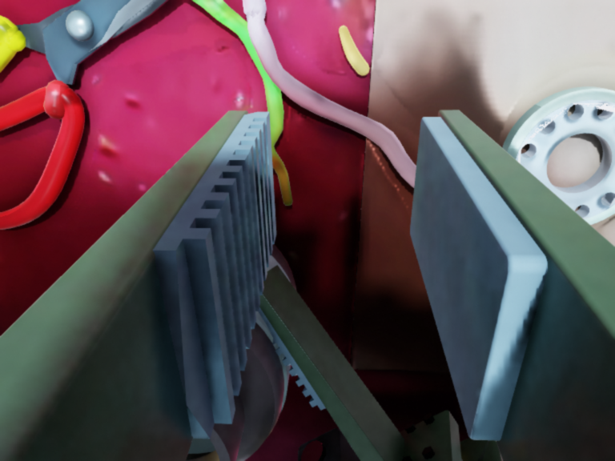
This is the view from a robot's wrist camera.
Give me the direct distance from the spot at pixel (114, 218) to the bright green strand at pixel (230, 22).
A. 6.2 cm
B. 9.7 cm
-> B.
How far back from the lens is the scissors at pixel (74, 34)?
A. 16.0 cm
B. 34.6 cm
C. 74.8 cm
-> A.
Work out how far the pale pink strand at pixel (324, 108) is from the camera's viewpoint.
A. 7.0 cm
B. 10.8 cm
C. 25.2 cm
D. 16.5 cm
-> D.
